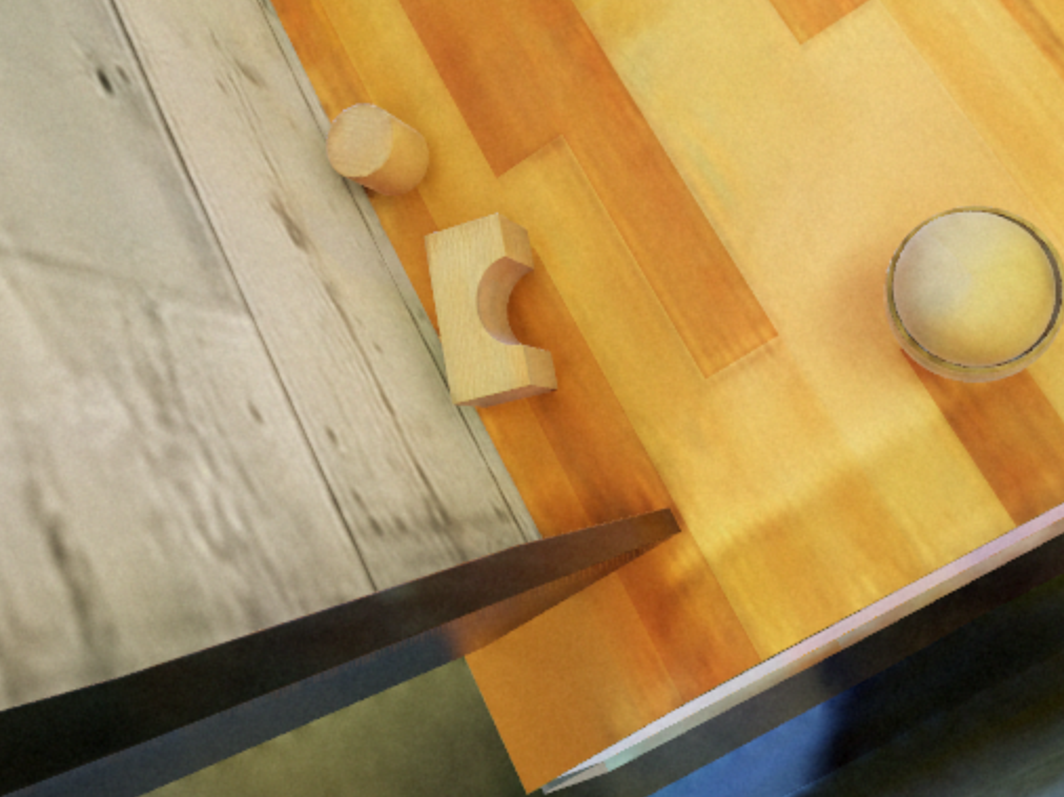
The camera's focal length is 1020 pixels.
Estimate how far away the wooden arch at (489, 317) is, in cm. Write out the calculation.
Real span ~ 6.4 cm
Endpoints: (471, 221), (506, 401)
Span in the image = sqrt((506 - 471)**2 + (401 - 221)**2) = 183 px
Distance from the camera = focal length * real span / span in the image = 1020 * 6.4 / 183 = 35.7 cm
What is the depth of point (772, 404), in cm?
34.1
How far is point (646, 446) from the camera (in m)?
0.352
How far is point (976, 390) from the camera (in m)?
0.322
